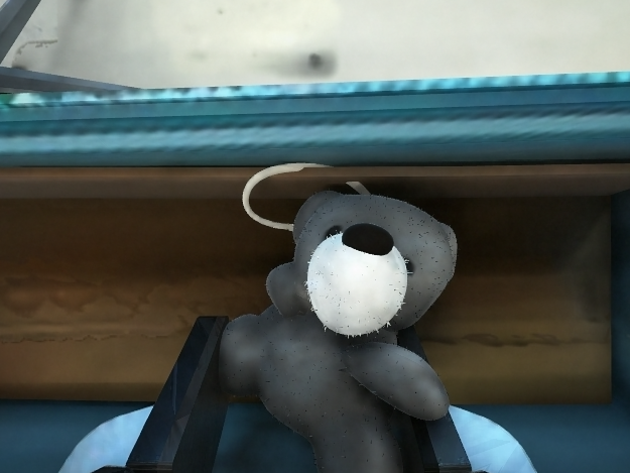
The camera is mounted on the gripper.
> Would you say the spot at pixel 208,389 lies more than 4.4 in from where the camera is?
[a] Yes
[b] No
[b] No
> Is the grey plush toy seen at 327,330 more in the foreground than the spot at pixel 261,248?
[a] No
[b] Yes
[b] Yes
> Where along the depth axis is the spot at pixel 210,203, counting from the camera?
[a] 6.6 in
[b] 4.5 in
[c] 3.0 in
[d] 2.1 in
[b] 4.5 in
